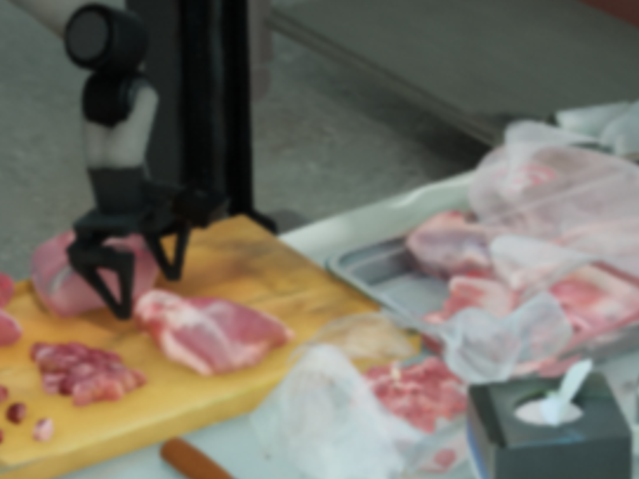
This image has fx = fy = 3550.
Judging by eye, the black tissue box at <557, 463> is 304 centimetres from the camera.
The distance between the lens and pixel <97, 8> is 339 centimetres.
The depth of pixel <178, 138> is 400 centimetres.
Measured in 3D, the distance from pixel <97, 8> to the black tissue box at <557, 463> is 68 centimetres.
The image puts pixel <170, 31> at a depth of 395 centimetres.
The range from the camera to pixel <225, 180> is 404 centimetres.
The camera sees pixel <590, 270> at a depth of 350 centimetres.
